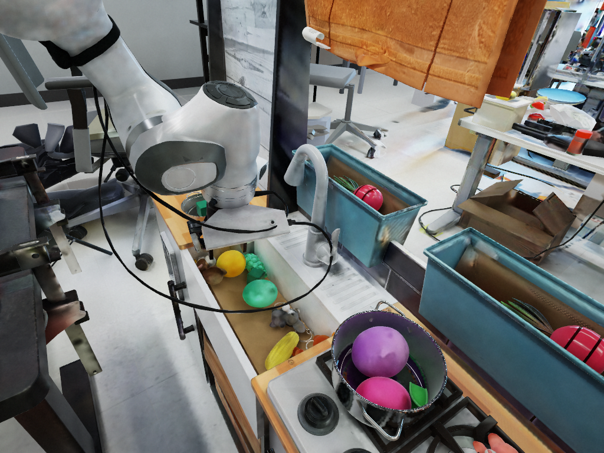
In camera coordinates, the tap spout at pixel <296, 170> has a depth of 24.7 in.
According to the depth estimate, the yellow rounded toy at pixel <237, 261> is 28.1 in from the camera.
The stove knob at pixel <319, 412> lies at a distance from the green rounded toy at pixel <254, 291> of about 11.1 in.
